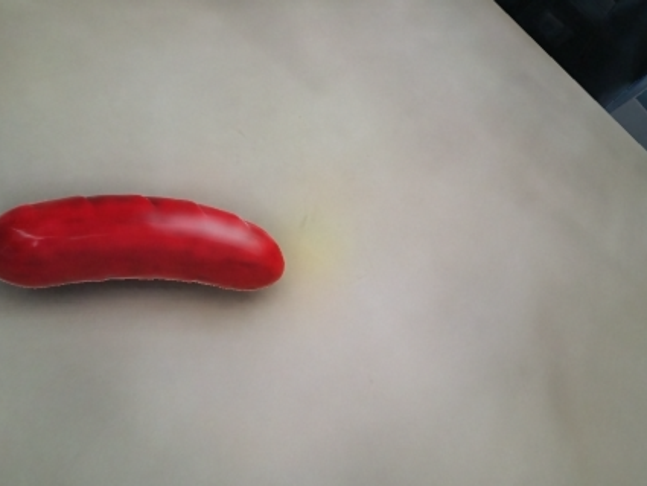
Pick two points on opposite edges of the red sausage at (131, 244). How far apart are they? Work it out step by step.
Real size: about 2.7 cm
Opposite edges: (131, 278), (132, 195)
Apparent size = sqrt((132 - 131)^2 + (278 - 195)^2) = 83 px
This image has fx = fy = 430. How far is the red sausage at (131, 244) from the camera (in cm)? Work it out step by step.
Distance from the camera = focal length * real size / apparent size = 430 * 2.7 / 83 = 14.0 cm
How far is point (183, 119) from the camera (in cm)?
19.8
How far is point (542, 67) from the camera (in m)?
0.451
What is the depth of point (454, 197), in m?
0.267
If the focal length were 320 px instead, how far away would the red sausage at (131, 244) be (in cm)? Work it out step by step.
Distance from the camera = focal length * real size / apparent size = 320 * 2.7 / 83 = 10.4 cm
